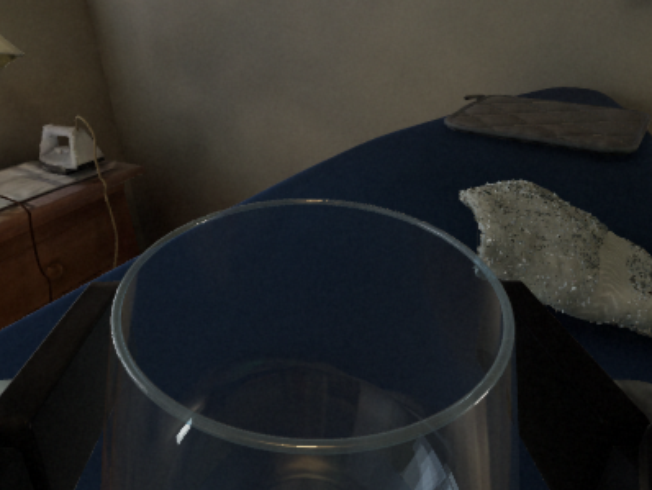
Is my end effector aligned on the white towel at (518, 230) inside 2 inches? Answer yes or no.
no
How far must the jaws travel forward to reach the level of the white towel at (518, 230) in inches? Round it.
4 inches
